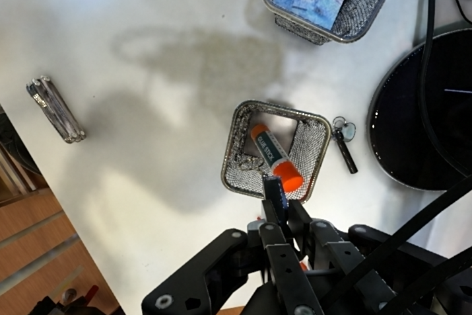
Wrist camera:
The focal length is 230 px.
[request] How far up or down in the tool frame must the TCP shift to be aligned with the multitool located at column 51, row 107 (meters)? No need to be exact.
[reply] 0.08 m up.
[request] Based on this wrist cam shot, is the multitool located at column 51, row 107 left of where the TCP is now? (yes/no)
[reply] Yes.
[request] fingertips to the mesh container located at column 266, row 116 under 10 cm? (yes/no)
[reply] No.
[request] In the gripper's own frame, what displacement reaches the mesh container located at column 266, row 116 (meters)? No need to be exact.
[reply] 0.01 m to the right, 0.06 m up and 0.18 m forward.
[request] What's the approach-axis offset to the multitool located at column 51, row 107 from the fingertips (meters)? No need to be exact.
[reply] Approx. 0.19 m.
